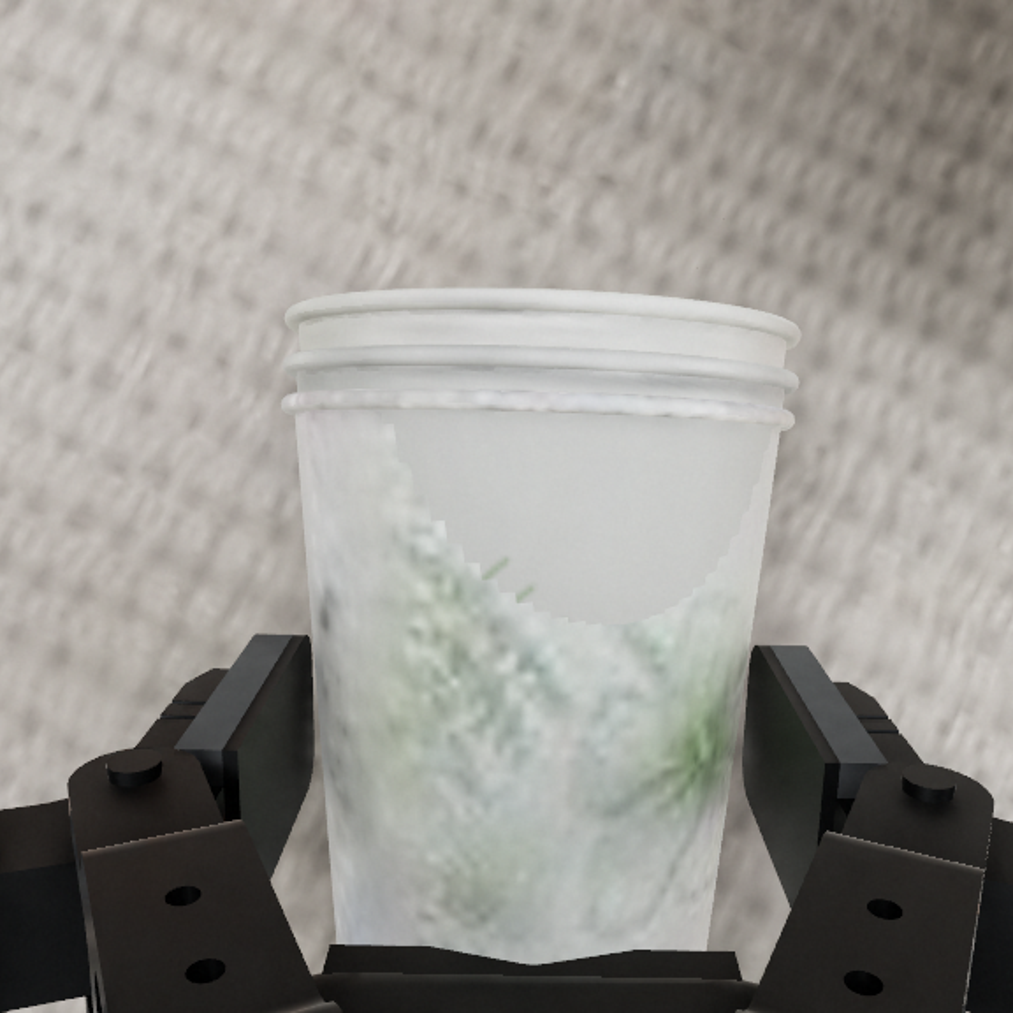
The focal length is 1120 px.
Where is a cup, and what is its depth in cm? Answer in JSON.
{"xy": [598, 537], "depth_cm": 12.8}
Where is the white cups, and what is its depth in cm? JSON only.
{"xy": [551, 748], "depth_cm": 13.0}
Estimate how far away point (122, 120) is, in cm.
19.8
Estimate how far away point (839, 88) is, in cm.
19.9
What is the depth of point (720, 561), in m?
0.14
